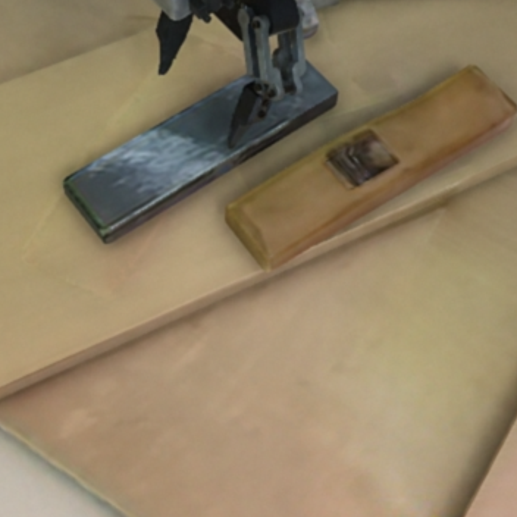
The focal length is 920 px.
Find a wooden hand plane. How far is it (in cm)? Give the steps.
Pixel: (357, 163)
Endpoints: (351, 130), (392, 198)
Span in pixels = √((392 − 351)² + (198 − 130)²) = 79 px
Physical span ≈ 5.9 cm
Distance from the camera = focal length × physical span ÷ span in pixels = 920 × 5.9 ÷ 79 = 68.7 cm
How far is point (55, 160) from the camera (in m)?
0.713
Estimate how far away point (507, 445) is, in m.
0.609
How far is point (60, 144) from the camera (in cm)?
72.1
